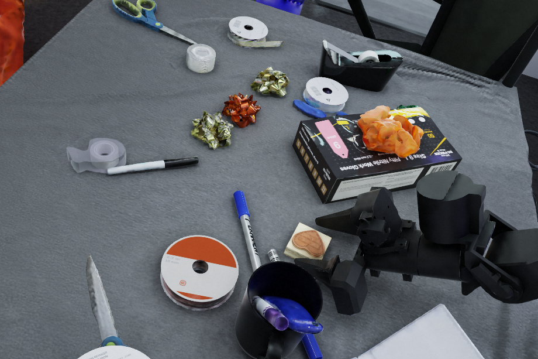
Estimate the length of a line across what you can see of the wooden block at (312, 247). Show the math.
True span ~ 5.1 cm
Opposite edges: (291, 237), (324, 254)
Span in pixels = sqrt((324 - 291)**2 + (254 - 237)**2) = 37 px
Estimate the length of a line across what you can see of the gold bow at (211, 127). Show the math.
True span ~ 6.4 cm
Opposite edges: (198, 118), (230, 140)
Span in pixels = sqrt((230 - 198)**2 + (140 - 118)**2) = 39 px
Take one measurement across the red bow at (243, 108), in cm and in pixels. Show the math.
True span ~ 6.3 cm
Opposite edges: (228, 97), (255, 118)
Span in pixels = sqrt((255 - 228)**2 + (118 - 97)**2) = 34 px
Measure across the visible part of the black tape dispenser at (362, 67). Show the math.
True span ~ 14.7 cm
Opposite edges: (319, 60), (395, 73)
Span in pixels = sqrt((395 - 319)**2 + (73 - 60)**2) = 77 px
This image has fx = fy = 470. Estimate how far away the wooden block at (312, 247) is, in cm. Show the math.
Depth = focal length * true span / span in pixels = 470 * 5.1 / 37 = 64.8 cm
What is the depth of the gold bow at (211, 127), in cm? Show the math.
Depth = focal length * true span / span in pixels = 470 * 6.4 / 39 = 77.1 cm
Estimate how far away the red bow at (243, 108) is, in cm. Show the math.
Depth = focal length * true span / span in pixels = 470 * 6.3 / 34 = 87.1 cm
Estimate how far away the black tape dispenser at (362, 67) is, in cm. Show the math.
Depth = focal length * true span / span in pixels = 470 * 14.7 / 77 = 89.7 cm
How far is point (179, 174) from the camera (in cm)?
72.1
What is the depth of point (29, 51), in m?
1.970
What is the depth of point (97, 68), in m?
0.842
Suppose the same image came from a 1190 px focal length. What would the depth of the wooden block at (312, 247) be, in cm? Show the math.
Depth = focal length * true span / span in pixels = 1190 * 5.1 / 37 = 164.0 cm
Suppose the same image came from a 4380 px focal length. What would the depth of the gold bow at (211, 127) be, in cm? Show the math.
Depth = focal length * true span / span in pixels = 4380 * 6.4 / 39 = 718.8 cm
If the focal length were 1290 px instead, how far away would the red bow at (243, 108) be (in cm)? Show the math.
Depth = focal length * true span / span in pixels = 1290 * 6.3 / 34 = 239.0 cm
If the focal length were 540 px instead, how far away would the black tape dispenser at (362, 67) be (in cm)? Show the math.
Depth = focal length * true span / span in pixels = 540 * 14.7 / 77 = 103.1 cm
